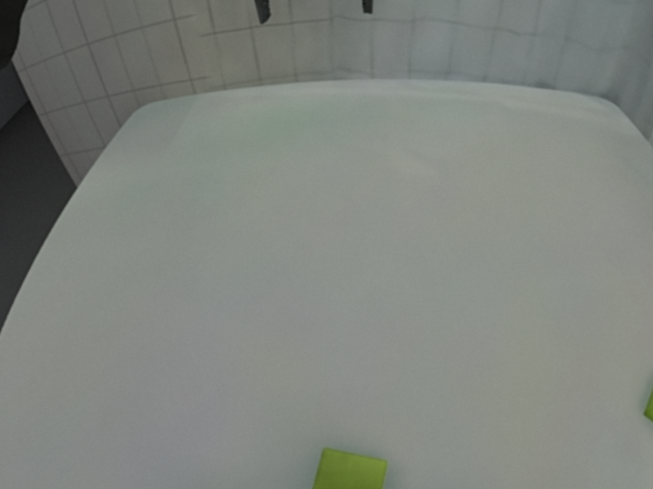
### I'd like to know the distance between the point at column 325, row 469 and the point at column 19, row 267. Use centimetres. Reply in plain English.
Just about 184.8 centimeters.

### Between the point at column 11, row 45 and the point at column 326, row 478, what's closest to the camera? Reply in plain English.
The point at column 326, row 478 is closer.

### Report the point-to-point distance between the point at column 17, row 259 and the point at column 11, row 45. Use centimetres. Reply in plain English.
Close to 169.6 centimeters.

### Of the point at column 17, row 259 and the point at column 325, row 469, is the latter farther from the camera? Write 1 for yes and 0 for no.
0

